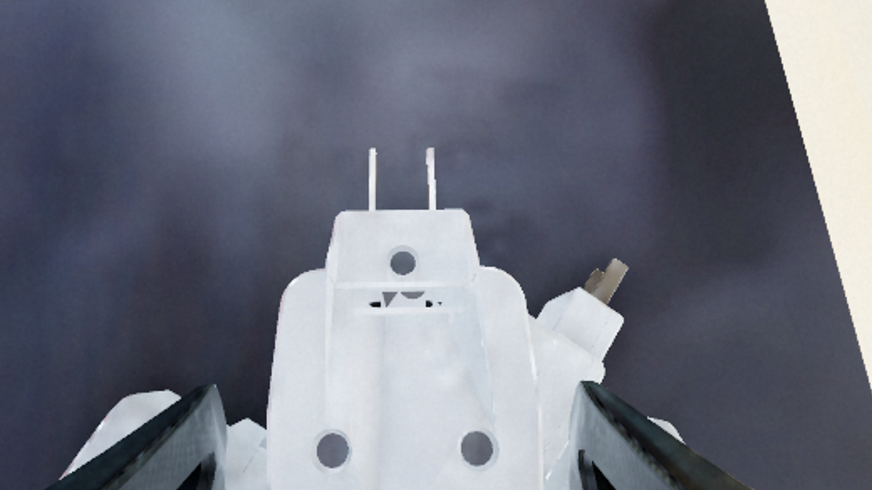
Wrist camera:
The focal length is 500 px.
<question>How far does pixel (731,244) sit from the gripper fingertips in cm?</question>
<answer>16.3</answer>
<question>Is the robot's tool lined up with pixel (126,271), allowing 4 cm of error?</question>
<answer>No</answer>
